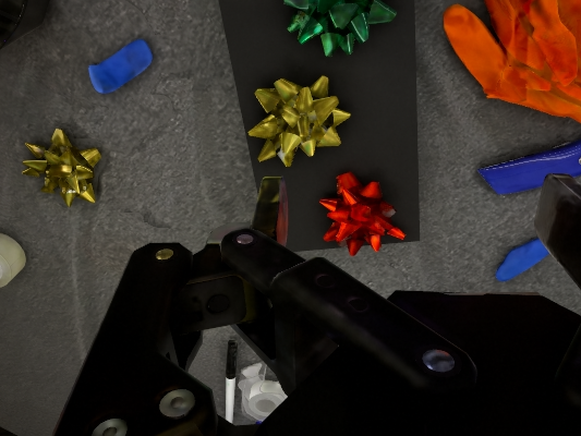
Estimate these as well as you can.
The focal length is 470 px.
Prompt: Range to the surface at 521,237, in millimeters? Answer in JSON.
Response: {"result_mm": 451}

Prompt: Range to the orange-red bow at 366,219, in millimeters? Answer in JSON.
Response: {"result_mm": 370}

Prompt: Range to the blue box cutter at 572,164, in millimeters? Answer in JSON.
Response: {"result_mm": 398}

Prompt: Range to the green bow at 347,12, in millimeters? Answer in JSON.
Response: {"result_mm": 292}

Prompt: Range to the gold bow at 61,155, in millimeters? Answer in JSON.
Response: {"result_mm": 426}

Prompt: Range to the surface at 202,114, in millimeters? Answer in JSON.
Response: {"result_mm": 418}

